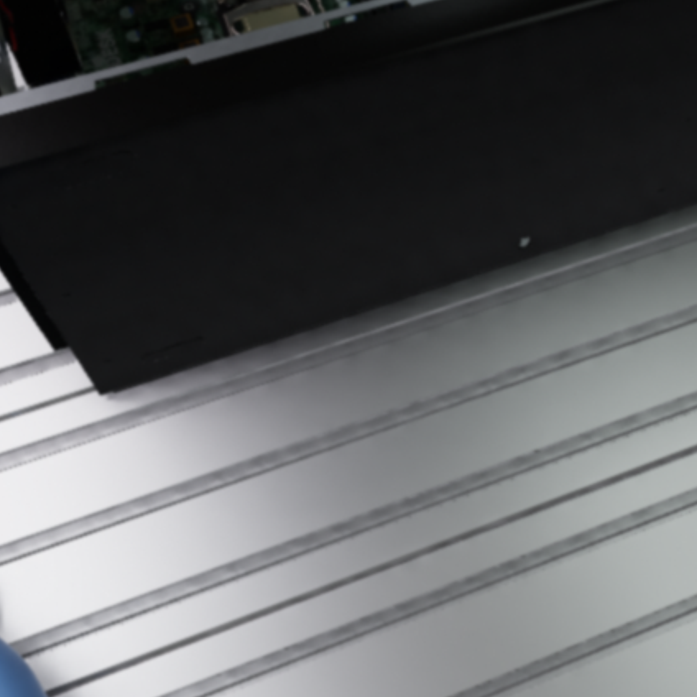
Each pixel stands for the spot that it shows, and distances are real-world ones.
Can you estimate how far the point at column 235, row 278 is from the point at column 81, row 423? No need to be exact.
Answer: 11 cm
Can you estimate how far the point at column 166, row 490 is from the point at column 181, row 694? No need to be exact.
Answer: 8 cm
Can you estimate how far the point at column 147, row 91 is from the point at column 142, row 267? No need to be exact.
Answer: 8 cm
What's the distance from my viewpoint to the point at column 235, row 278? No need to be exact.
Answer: 41 cm
